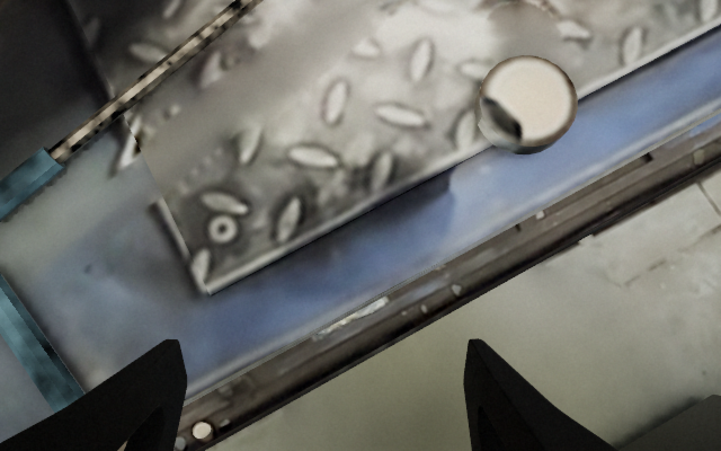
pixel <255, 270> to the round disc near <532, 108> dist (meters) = 0.142
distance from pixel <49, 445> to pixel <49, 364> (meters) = 0.165
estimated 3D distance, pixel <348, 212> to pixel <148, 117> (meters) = 0.106
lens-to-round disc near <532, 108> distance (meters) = 0.232
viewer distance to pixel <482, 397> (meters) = 0.106
